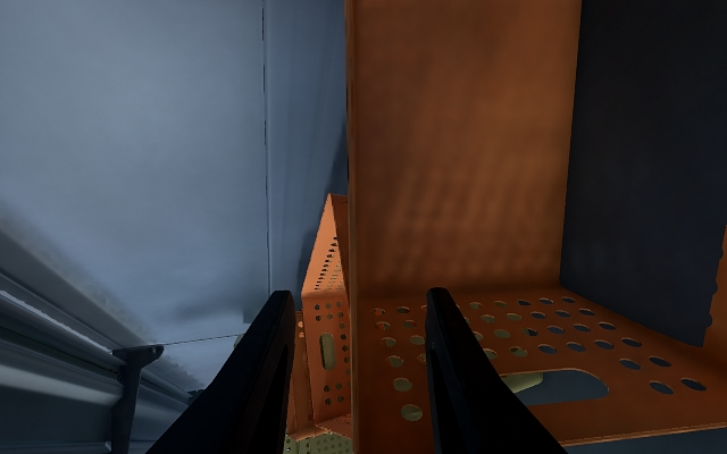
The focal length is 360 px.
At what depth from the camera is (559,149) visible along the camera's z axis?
0.226m

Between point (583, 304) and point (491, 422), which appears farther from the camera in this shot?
point (583, 304)

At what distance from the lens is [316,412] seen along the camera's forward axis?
1.472 ft

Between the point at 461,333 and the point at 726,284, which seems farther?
the point at 726,284

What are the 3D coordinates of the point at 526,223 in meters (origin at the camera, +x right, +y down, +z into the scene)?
(0.104, -0.003, 0.231)

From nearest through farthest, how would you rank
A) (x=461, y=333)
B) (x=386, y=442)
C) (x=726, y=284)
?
(x=461, y=333)
(x=386, y=442)
(x=726, y=284)

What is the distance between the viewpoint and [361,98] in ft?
0.674

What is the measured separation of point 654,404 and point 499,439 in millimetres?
121

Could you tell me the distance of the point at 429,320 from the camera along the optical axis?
10.3 centimetres

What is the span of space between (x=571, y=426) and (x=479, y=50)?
0.191 meters

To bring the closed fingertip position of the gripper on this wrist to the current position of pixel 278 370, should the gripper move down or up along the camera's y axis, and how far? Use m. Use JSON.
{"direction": "down", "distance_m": 0.017}

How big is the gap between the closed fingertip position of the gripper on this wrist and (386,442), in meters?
0.053

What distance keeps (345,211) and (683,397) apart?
0.200m

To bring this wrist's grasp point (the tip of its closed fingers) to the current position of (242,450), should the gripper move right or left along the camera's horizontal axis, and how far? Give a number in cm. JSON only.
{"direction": "left", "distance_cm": 2.1}

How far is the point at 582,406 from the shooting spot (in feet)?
0.451

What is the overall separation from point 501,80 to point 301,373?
0.427 m

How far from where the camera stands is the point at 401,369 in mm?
158

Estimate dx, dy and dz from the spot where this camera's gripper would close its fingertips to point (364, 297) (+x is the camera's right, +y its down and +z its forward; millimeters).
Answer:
(1, 22, 113)

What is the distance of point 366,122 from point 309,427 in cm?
40.9

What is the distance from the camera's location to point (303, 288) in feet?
1.604

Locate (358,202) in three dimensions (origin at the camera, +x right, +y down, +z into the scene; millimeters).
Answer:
(-3, -14, 215)

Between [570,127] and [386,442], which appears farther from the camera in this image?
[570,127]

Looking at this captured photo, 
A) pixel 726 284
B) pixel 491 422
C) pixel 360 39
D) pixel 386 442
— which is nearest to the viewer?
pixel 491 422

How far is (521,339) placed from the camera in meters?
0.180

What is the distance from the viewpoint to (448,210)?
223 mm

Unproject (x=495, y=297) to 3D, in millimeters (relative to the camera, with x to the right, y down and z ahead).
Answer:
(82, 44, 224)

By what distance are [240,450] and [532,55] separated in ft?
0.783
